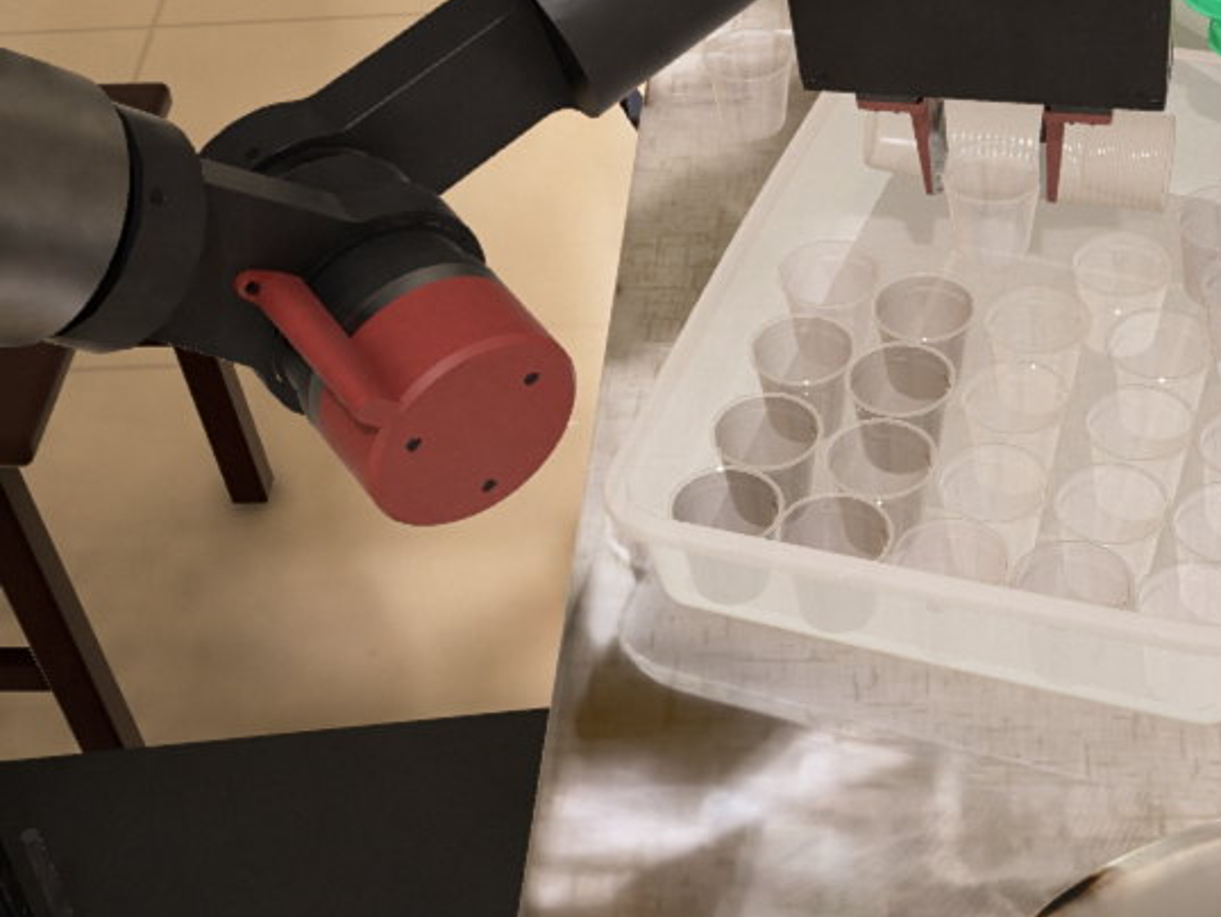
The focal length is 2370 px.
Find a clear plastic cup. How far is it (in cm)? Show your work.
Position in the image: (997, 205)
Opposite edges: (990, 138), (990, 267)
Size in the image = 267 - 138 = 129 px
Physical size ≈ 5.5 cm
Distance from the camera = focal length * physical size / size in the image = 2370 * 5.5 / 129 = 101.0 cm
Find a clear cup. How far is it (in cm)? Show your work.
Position in the image: (1138, 436)
Opposite edges: (1087, 404), (1186, 455)
Size in the image = sqrt((1186 - 1087)^2 + (455 - 404)^2) = 111 px
Physical size ≈ 4.5 cm
Distance from the camera = focal length * physical size / size in the image = 2370 * 4.5 / 111 = 96.1 cm
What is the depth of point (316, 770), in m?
1.506
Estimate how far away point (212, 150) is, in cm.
64.2
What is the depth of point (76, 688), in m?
1.726
